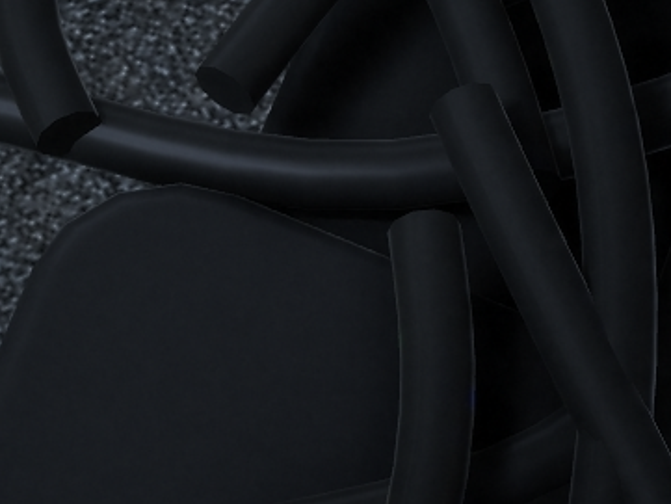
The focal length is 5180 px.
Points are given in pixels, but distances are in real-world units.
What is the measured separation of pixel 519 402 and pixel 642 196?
24 millimetres

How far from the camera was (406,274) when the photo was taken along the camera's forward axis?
19.71 inches

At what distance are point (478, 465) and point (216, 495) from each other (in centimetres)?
2.6

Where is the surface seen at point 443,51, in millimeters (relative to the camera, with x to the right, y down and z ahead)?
(11, -21, 542)

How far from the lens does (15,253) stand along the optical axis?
1398mm

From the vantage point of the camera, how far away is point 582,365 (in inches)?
19.49

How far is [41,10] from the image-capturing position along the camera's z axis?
528 mm

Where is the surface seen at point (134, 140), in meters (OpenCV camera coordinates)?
(-0.020, -0.011, 0.524)

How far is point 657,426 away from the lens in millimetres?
495

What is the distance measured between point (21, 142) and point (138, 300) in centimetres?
2.4

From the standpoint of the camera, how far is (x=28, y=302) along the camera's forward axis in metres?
0.515

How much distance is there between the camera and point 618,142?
0.509 metres

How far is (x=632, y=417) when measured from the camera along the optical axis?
0.492 meters

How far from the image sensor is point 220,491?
0.502 meters

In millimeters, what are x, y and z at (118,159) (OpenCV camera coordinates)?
(-22, -9, 525)
